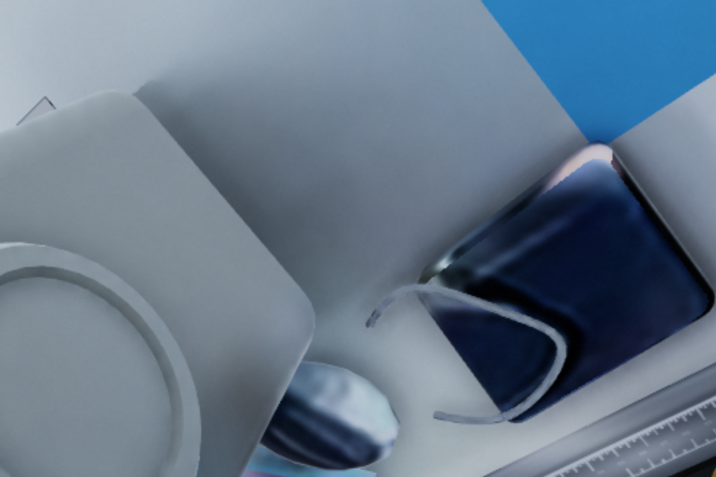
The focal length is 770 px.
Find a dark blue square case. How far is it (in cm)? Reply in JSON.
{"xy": [630, 286], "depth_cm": 29.4}
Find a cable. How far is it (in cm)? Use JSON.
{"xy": [557, 339], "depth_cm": 30.5}
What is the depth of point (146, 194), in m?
0.276
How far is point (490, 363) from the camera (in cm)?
32.0
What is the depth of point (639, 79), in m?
0.282
